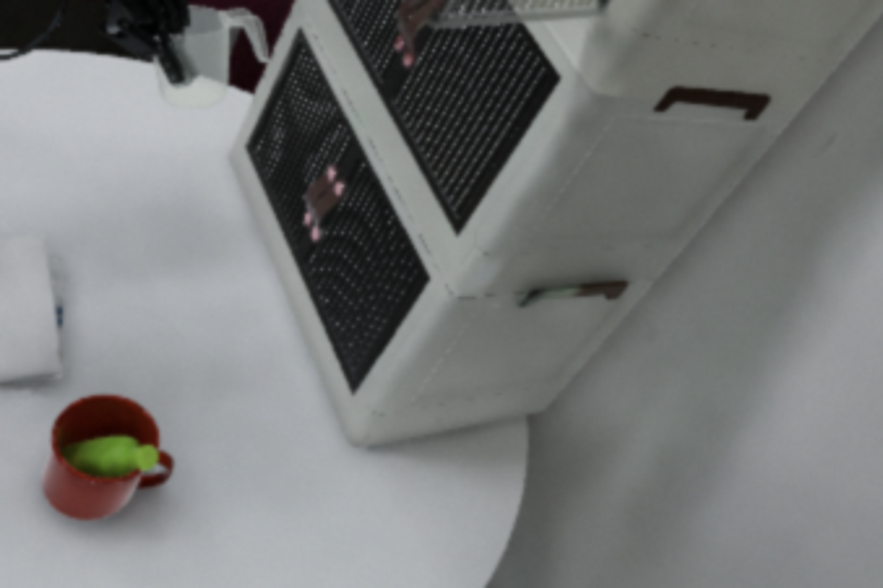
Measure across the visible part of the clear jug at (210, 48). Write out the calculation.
Physical size ≈ 10.6 cm
Endpoints: (210, 7), (210, 106)
Apparent size = 106 − 7 = 99 px
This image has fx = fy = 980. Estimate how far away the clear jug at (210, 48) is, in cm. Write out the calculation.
Depth = focal length × physical size / apparent size = 980 × 10.6 / 99 = 104.9 cm
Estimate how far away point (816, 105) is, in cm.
101.2
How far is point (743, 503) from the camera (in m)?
1.083
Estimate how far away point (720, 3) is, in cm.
79.2
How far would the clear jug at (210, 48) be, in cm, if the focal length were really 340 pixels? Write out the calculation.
Depth = focal length × physical size / apparent size = 340 × 10.6 / 99 = 36.4 cm
